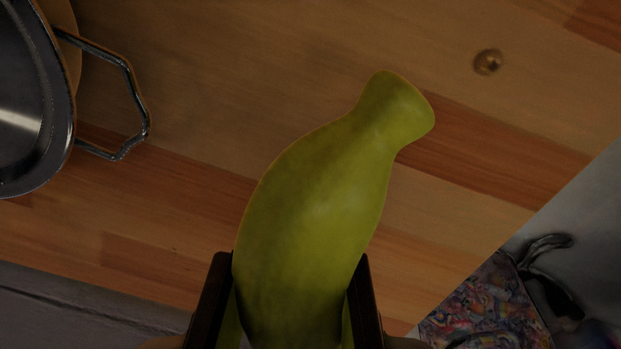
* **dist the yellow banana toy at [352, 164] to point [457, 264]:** 122 millimetres
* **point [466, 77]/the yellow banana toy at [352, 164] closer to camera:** The yellow banana toy at [352, 164]
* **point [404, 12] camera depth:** 113 millimetres
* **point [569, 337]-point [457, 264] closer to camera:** Point [457, 264]
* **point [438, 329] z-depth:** 1011 millimetres
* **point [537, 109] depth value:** 127 millimetres
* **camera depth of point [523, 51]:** 116 millimetres
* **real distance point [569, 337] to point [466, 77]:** 1341 millimetres
